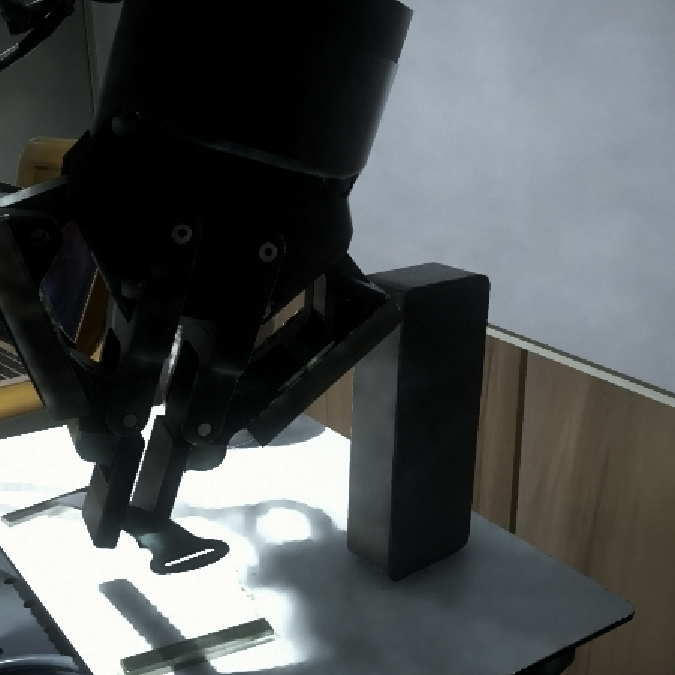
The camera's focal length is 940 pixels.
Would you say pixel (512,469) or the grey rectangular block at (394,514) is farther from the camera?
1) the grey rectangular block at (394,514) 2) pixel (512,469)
2) pixel (512,469)
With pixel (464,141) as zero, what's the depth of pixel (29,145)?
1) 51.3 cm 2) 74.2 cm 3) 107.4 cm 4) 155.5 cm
1) 51.3 cm
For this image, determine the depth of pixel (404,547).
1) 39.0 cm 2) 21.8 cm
1) 39.0 cm
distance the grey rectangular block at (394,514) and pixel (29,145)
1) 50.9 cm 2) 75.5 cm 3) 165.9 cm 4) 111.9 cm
4) 111.9 cm
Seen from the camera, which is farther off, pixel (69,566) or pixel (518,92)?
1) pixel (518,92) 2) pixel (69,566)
1) pixel (518,92)
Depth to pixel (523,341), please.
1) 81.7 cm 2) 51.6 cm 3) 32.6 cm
1) 81.7 cm
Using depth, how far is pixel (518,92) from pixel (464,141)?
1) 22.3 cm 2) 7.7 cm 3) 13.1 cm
2) 7.7 cm
